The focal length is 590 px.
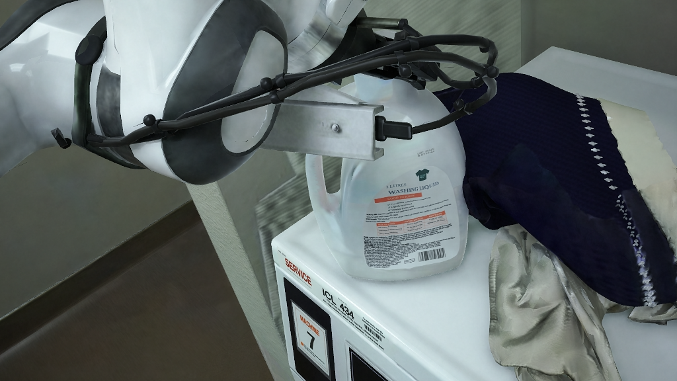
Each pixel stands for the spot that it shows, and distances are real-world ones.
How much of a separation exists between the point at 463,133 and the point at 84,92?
486 mm

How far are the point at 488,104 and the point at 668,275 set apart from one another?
10.21 inches

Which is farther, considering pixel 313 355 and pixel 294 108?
pixel 313 355

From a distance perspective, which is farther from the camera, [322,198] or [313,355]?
[313,355]

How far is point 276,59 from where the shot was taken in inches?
13.53

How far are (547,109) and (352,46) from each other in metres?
0.294

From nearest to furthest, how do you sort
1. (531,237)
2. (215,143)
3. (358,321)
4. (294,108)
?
(215,143)
(294,108)
(531,237)
(358,321)

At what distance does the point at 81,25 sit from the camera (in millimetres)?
344

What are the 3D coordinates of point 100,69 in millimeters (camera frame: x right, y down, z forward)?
(-130, -66, 325)

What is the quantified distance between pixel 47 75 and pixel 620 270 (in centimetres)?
51.0

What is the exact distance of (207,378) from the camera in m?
2.064

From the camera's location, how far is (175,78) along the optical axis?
30.6 cm

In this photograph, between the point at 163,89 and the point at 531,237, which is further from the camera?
the point at 531,237

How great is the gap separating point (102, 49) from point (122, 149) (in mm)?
55

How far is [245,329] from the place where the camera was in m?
2.202

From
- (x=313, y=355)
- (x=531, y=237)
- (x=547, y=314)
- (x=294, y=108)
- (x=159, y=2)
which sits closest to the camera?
(x=159, y=2)

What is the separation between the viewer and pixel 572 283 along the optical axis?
59.8 cm

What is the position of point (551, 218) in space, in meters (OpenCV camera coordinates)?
(0.220, 0.029, 0.613)

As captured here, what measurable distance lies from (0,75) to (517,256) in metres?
0.514

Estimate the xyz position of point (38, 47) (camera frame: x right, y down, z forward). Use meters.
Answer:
(-0.176, -0.084, 0.348)

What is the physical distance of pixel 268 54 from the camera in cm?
33.6

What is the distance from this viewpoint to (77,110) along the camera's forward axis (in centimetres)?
33.3

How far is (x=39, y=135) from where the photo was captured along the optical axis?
1.216 feet
